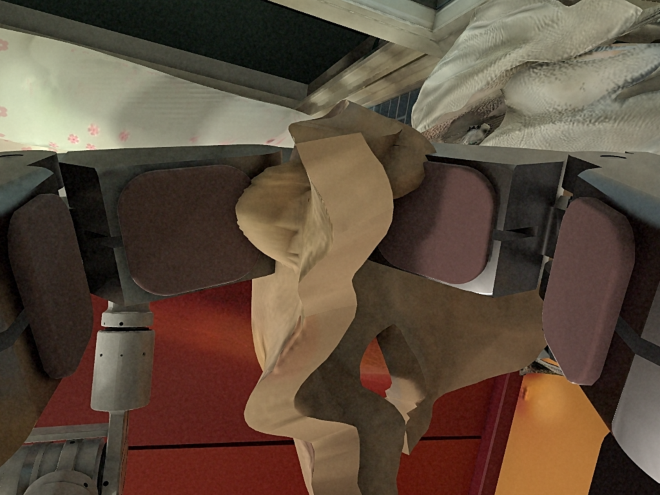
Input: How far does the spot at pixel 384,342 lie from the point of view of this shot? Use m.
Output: The camera is 0.165 m from the spot at pixel 384,342.
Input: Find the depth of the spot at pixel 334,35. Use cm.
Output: Maybe 181.6 cm.
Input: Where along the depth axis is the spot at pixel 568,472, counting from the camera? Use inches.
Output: Estimated at 46.6 in.
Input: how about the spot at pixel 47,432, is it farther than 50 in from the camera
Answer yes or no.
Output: no
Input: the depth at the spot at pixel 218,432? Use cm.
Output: Depth: 112.8 cm.
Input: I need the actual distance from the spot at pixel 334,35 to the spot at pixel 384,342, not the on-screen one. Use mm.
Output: I'd say 1919 mm.
